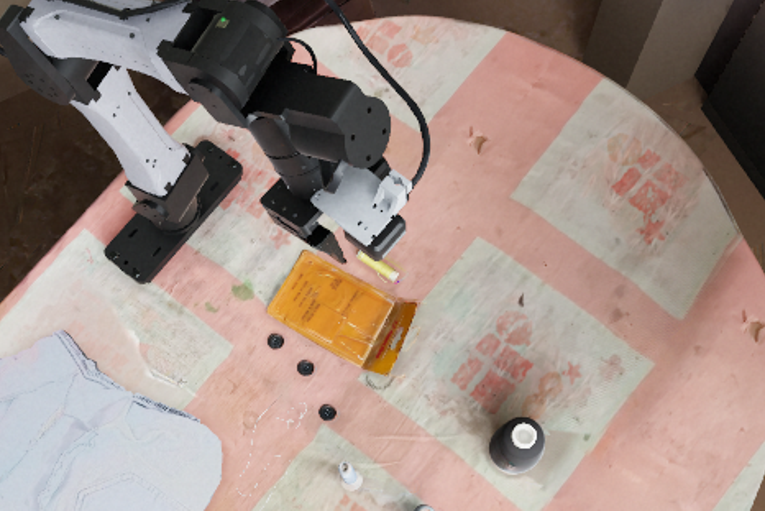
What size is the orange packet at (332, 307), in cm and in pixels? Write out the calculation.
Actual size ≈ 16.4 cm
Opposite edges: (284, 283), (403, 342)
Size in pixels = √((403 − 284)² + (342 − 283)²) = 133 px
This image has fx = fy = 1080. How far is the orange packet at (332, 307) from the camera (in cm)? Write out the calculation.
Distance from the camera = focal length × actual size ÷ size in pixels = 1080 × 16.4 ÷ 133 = 133.2 cm
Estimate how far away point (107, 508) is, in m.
1.249
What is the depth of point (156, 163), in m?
1.178
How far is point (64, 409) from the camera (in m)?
1.298
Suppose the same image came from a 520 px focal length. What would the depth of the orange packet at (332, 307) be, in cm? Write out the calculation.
Distance from the camera = focal length × actual size ÷ size in pixels = 520 × 16.4 ÷ 133 = 64.1 cm
